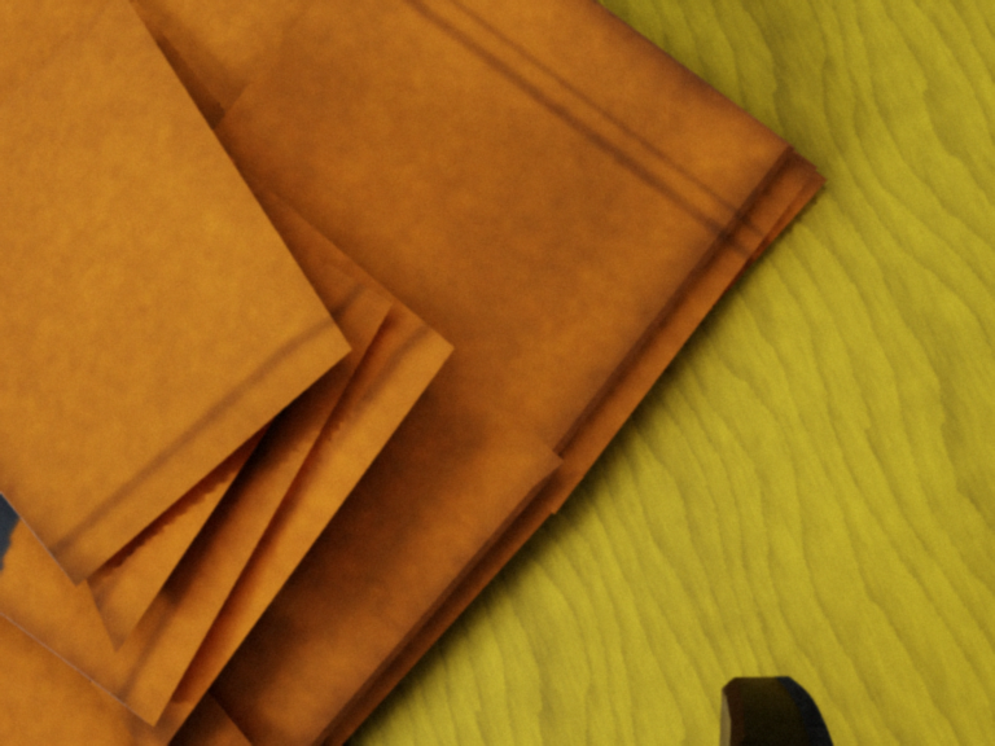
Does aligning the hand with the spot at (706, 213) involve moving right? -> Nope
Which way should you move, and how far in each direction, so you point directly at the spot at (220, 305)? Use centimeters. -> 8.6 centimeters left and 2.8 centimeters up
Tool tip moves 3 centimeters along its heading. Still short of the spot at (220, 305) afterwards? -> Yep
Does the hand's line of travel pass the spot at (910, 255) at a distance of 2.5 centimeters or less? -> Nope
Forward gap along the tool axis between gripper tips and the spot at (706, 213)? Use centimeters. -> 9.6 centimeters
